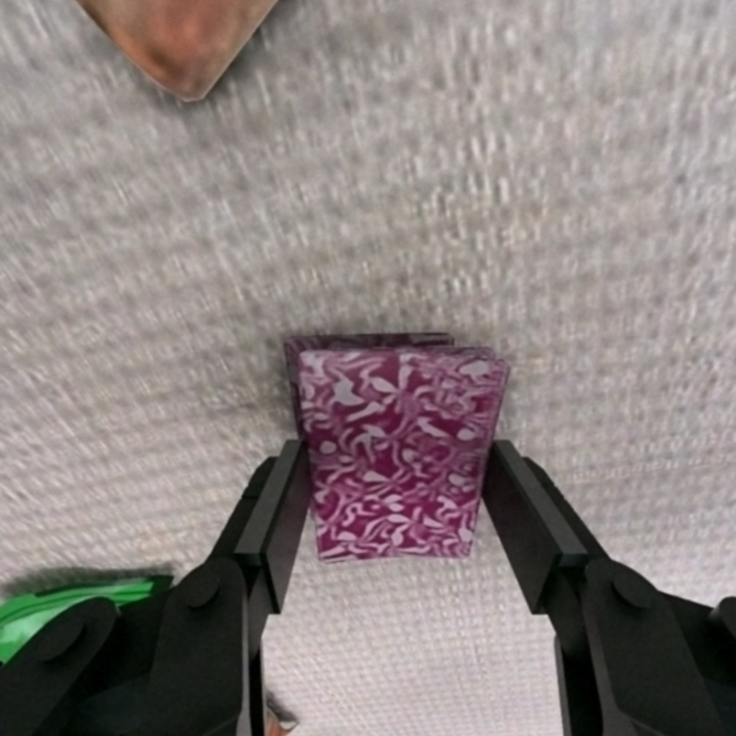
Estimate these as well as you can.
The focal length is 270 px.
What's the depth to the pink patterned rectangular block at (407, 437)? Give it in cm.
8.8 centimetres
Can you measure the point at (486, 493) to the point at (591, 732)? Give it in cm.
4.6 centimetres
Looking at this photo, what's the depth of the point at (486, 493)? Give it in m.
0.089 metres
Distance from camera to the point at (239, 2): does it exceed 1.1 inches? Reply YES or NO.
YES
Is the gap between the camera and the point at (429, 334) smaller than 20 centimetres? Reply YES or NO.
YES
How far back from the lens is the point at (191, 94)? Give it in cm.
5.7 centimetres
